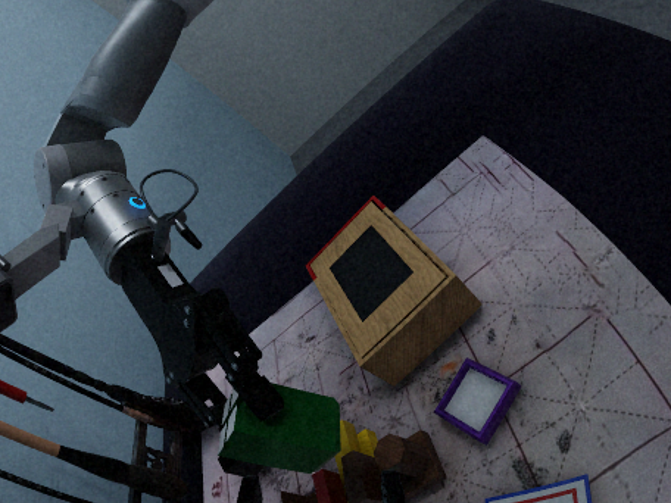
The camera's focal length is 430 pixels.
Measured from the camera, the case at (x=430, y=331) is 34.3 centimetres away.
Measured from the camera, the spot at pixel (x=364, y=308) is 36.8 centimetres away.
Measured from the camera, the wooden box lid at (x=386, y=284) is 36.5 centimetres away.
